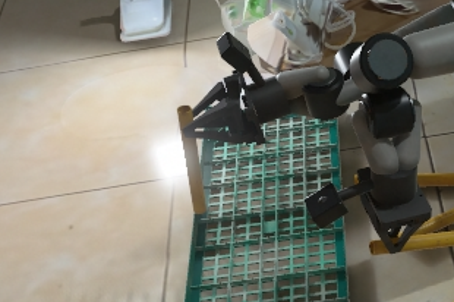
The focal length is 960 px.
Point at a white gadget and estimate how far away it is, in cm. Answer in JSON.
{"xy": [270, 46], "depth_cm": 168.1}
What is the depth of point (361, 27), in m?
1.814
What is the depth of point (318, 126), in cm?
160.5
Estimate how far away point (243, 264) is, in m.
1.386
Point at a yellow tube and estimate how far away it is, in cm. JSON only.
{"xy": [441, 238], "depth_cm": 126.8}
